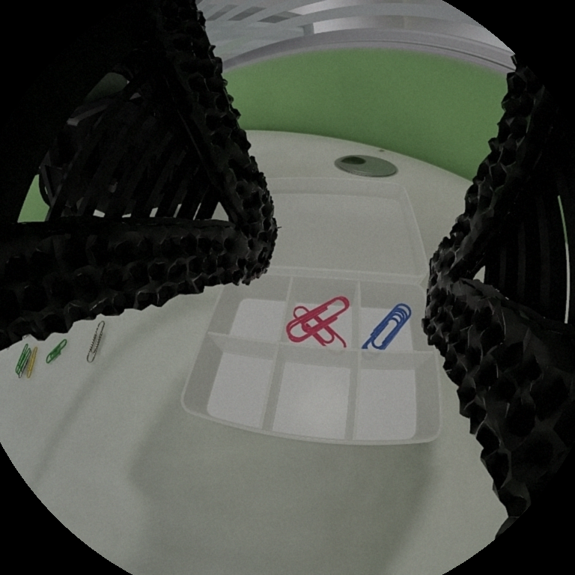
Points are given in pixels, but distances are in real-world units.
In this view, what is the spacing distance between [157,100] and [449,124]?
11.52 inches

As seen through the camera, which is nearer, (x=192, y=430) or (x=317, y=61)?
(x=192, y=430)

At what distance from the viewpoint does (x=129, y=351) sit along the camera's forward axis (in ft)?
0.298

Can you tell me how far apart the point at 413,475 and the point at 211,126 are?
0.111 m

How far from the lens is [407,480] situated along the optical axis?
4.8 centimetres

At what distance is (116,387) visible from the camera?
3.08 inches

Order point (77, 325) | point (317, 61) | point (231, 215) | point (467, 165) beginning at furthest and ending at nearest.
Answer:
point (317, 61) → point (467, 165) → point (77, 325) → point (231, 215)

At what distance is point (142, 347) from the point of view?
0.092 m

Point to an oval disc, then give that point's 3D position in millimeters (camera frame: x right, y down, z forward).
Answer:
[361, 163], at (76, -128, 199)

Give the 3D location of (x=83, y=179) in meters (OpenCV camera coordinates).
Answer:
(-0.107, -0.057, 0.074)

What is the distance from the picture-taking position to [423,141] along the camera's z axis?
20.0 centimetres

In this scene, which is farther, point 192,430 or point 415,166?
point 415,166

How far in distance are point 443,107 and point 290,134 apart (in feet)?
0.796

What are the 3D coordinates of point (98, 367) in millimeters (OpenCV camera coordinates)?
(-101, 43, 85)

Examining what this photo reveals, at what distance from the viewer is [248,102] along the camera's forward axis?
33.6cm

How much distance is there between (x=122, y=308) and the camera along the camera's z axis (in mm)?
28

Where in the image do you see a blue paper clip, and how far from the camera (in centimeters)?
(392, 332), 7.6 centimeters

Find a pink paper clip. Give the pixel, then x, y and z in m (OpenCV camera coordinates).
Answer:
(318,308), at (0.011, 0.008, 0.080)

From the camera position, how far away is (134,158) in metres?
0.026

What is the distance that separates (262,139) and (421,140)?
0.239 m
